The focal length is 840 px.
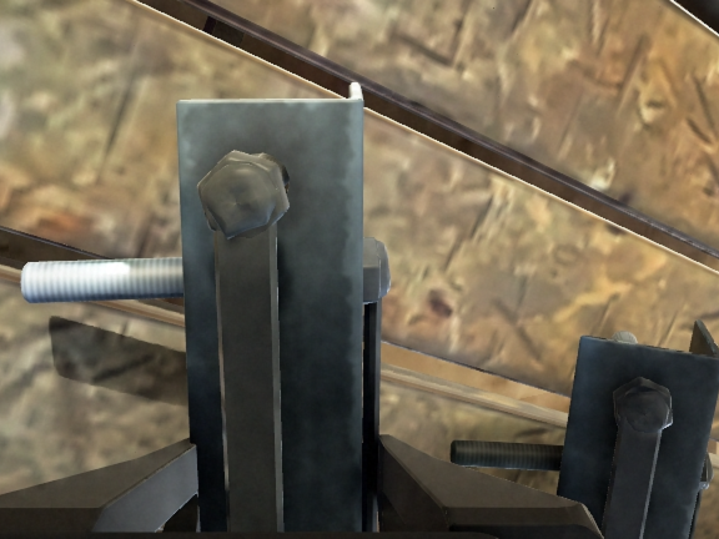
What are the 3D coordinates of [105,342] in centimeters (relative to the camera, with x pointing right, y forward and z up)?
(-5.7, 18.5, -1.6)

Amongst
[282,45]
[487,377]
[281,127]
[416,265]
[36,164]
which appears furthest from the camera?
[487,377]

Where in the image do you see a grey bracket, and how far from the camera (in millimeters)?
(259, 412), 144 millimeters

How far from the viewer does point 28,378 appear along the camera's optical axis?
17.9cm

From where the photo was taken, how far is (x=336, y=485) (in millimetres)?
166

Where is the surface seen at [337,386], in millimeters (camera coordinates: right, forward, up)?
(-4, 159, -22)

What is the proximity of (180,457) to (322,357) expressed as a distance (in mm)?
31

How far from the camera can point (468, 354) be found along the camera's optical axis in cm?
23.7

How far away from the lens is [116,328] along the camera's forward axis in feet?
0.609

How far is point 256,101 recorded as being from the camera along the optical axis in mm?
144

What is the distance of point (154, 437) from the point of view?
19.8 cm

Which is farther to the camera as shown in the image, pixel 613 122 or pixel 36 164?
pixel 613 122

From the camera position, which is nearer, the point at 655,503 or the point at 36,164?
the point at 36,164

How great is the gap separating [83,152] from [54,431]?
0.063 meters

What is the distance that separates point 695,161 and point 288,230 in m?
0.159

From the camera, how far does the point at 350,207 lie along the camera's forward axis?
0.490 ft

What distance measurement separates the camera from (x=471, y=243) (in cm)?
22.6

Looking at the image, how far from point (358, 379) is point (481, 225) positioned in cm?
8.1
